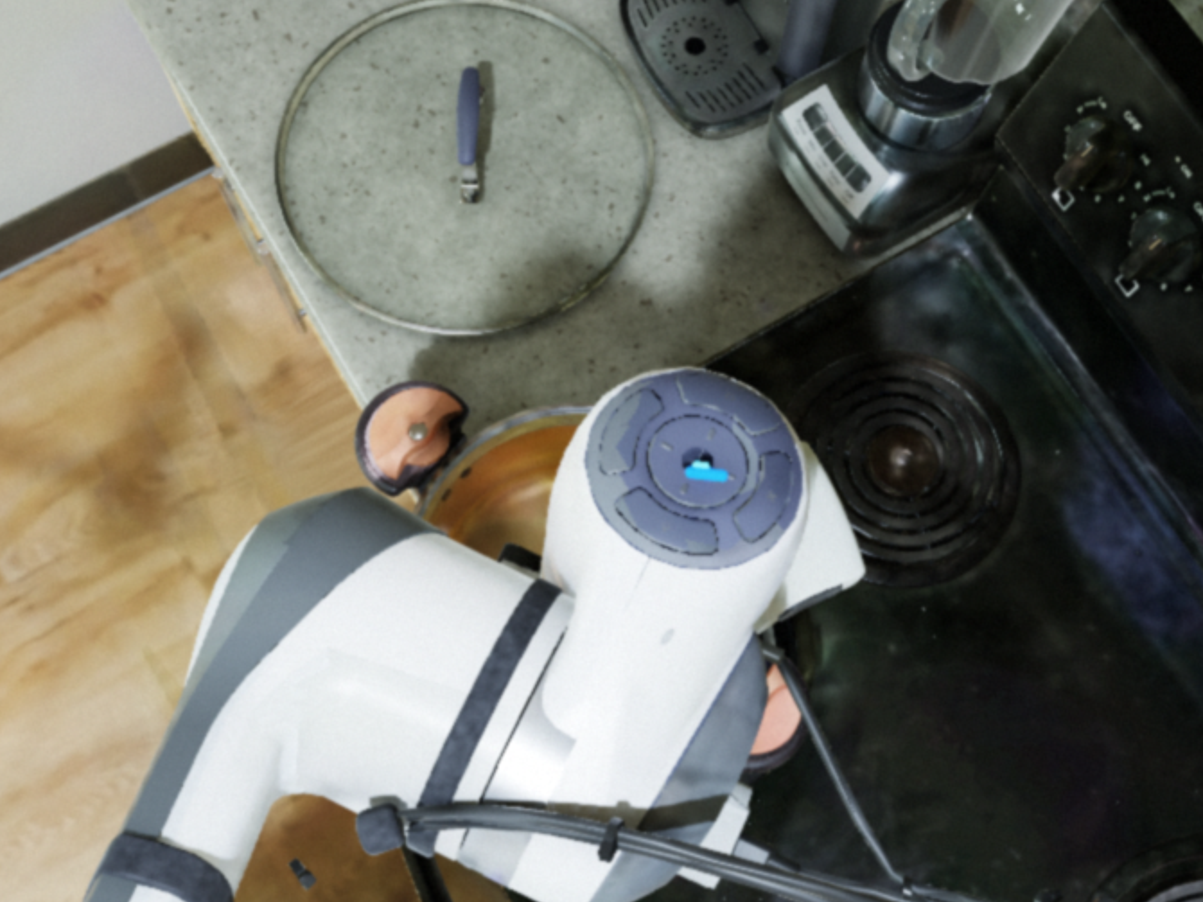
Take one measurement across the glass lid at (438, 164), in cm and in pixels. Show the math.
Actual span ≈ 31.4 cm
Edges: (272, 164), (655, 164)
Span in the image = 655 - 272 = 383 px
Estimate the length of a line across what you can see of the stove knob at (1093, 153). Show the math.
Actual span ≈ 5.0 cm
Edges: (1092, 192), (1096, 115)
Span in the image = sqrt((1096 - 1092)^2 + (192 - 115)^2) = 77 px
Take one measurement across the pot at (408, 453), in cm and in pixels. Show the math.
Actual span ≈ 8.0 cm
Edges: (368, 480), (446, 387)
Span in the image = sqrt((446 - 368)^2 + (480 - 387)^2) = 121 px
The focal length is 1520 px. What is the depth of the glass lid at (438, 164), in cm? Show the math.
Depth = focal length * actual span / span in the image = 1520 * 31.4 / 383 = 124.6 cm
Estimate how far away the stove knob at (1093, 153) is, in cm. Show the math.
Depth = focal length * actual span / span in the image = 1520 * 5.0 / 77 = 98.7 cm
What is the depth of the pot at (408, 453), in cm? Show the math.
Depth = focal length * actual span / span in the image = 1520 * 8.0 / 121 = 100.5 cm
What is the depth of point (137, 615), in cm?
202.3
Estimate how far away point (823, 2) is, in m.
1.166
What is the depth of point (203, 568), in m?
2.044
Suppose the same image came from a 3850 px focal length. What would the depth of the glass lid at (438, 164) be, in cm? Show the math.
Depth = focal length * actual span / span in the image = 3850 * 31.4 / 383 = 315.6 cm
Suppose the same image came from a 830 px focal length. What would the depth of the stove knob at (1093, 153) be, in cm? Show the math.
Depth = focal length * actual span / span in the image = 830 * 5.0 / 77 = 53.9 cm
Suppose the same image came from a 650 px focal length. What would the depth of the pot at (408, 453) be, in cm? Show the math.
Depth = focal length * actual span / span in the image = 650 * 8.0 / 121 = 43.0 cm
